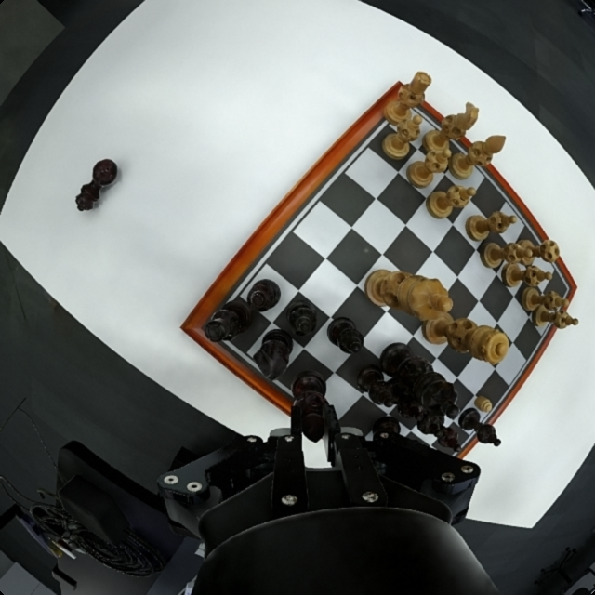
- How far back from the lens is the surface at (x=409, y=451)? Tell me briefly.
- Maybe 10.9 cm.
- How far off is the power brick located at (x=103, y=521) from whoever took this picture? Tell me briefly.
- About 21.3 cm from the camera.
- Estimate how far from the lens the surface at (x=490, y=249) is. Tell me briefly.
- 25.5 cm, roughly.
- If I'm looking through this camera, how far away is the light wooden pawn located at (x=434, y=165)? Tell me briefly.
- 21.4 cm from the camera.
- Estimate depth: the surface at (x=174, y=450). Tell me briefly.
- Estimated at 107.5 cm.
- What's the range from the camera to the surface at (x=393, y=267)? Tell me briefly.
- Around 26.7 cm.
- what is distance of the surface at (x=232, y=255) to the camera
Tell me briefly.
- About 28.4 cm from the camera.
